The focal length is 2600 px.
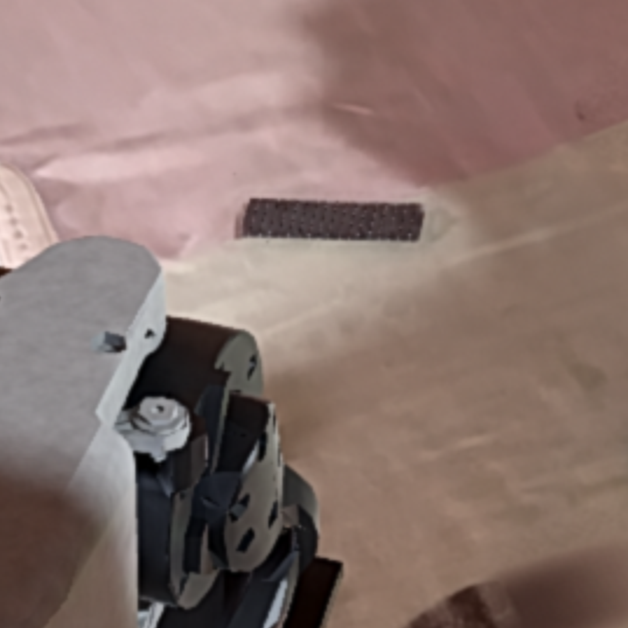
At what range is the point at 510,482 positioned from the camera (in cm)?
87.8

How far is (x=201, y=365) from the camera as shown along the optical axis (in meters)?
0.540

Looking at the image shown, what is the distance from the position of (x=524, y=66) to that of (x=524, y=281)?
4.07 inches

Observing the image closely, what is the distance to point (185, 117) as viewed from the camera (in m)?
0.988

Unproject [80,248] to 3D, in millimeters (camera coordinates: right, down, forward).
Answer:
(-49, -14, 546)

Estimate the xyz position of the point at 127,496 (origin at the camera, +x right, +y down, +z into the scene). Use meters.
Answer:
(-0.036, 0.035, 0.497)

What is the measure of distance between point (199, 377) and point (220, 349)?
0.010 m

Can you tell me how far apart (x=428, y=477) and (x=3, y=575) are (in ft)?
1.410

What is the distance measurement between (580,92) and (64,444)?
522mm

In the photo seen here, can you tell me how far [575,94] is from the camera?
3.217 ft

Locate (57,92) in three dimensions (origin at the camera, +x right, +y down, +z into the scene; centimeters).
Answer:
(-9.9, -8.5, 100.1)

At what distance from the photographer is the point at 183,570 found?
547 mm

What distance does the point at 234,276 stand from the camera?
3.084 ft

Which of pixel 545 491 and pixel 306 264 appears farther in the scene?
pixel 306 264

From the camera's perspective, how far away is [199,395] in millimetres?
534

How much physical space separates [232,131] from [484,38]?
0.345 ft

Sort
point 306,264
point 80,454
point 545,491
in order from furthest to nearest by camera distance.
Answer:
point 306,264 > point 545,491 > point 80,454

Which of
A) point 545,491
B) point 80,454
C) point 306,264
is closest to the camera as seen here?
point 80,454

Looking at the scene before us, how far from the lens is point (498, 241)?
94.1 cm

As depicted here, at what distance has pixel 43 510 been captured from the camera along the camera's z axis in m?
0.477

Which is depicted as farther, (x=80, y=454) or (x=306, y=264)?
(x=306, y=264)

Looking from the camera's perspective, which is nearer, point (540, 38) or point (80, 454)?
point (80, 454)

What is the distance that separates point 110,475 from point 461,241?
464 millimetres
